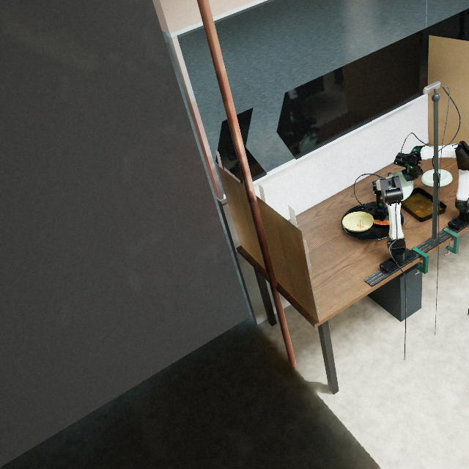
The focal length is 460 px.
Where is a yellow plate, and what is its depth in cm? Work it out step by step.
Location: (360, 224)
Edges: (342, 222), (373, 222)
Size in the image = 373 - 342 = 31 px
Real size: about 18.4 cm
Distance from the camera = focal length * real size / size in the image = 460 * 18.4 / 31 = 273.0 cm
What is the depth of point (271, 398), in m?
2.86
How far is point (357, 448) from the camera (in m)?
2.50
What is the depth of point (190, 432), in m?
2.80
